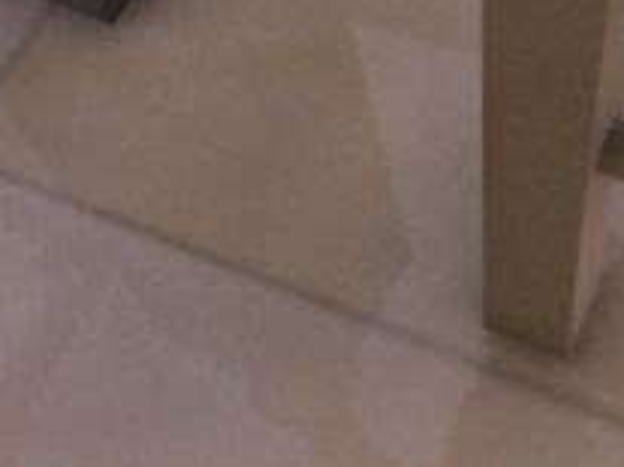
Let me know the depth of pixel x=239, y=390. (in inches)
about 17 inches
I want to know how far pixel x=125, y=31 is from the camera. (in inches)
about 20 inches
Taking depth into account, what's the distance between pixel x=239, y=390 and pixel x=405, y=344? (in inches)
about 2 inches
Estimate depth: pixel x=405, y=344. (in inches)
about 17 inches
